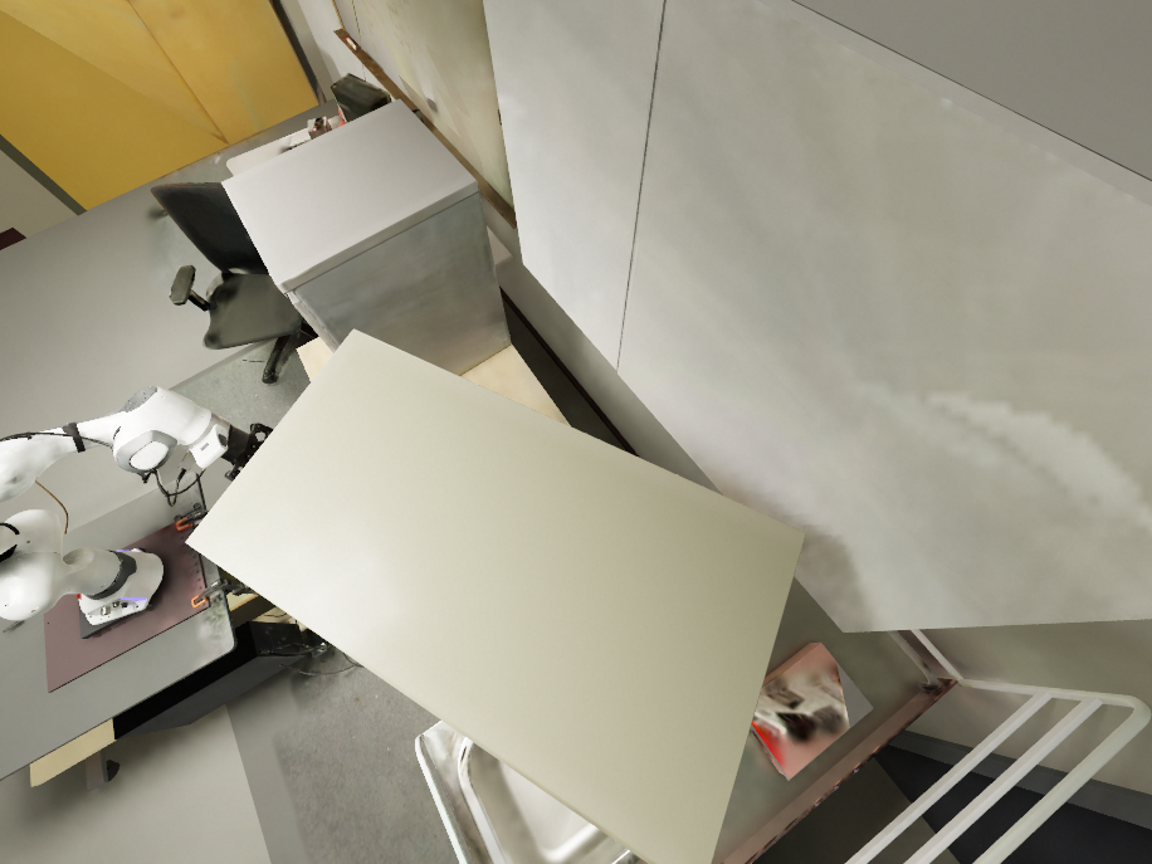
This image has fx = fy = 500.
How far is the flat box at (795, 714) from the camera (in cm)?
114.0
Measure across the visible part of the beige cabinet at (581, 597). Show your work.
Actual size ≈ 71.2 cm
Opposite edges: (296, 400), (753, 716)
Size in pixels = √((753 - 296)² + (716 - 400)²) = 556 px
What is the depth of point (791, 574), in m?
0.597
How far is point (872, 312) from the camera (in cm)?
44.9
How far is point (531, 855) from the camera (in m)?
1.187
